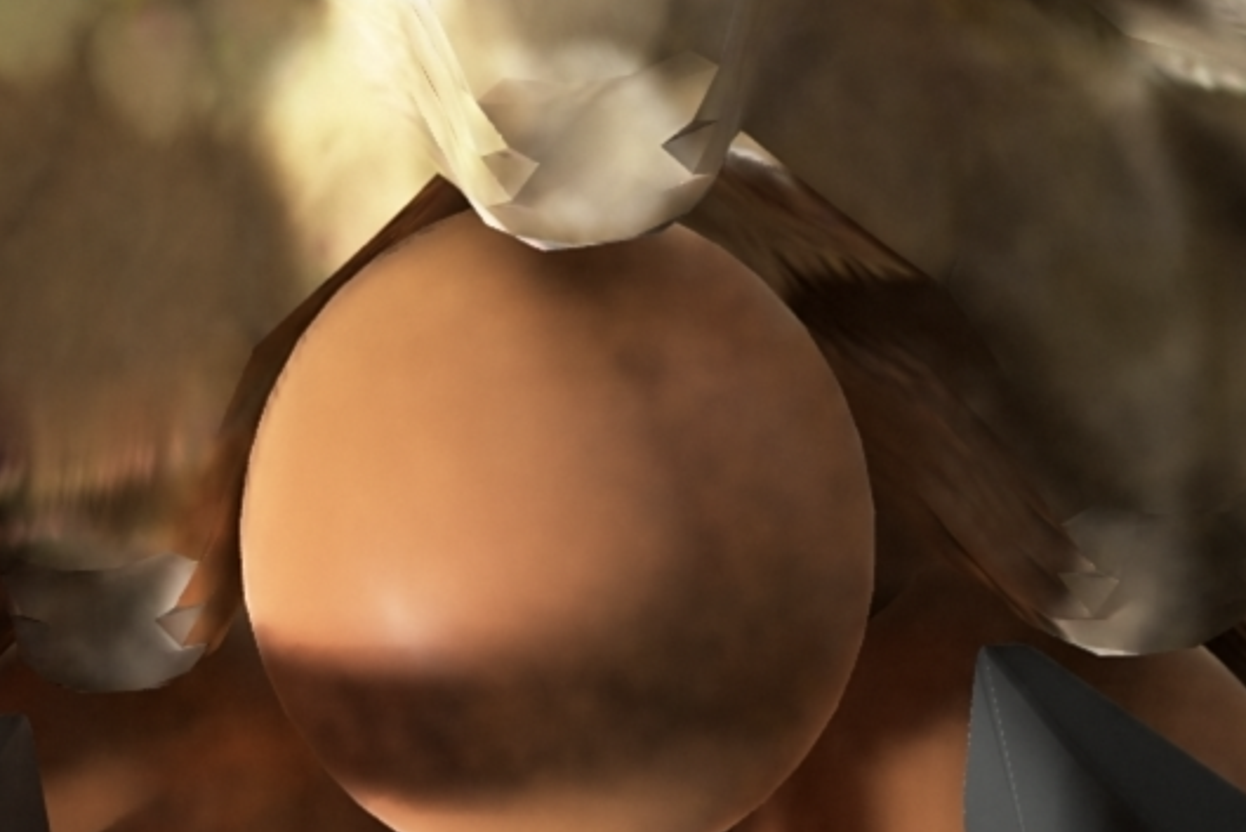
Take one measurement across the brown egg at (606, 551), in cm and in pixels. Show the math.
Real size ≈ 3.9 cm
Endpoints: (240, 522), (873, 573)
Apparent size = √((873 - 240)² + (573 - 522)²) = 635 px
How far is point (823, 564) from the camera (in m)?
0.11
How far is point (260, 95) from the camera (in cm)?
13.9
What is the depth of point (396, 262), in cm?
12.2
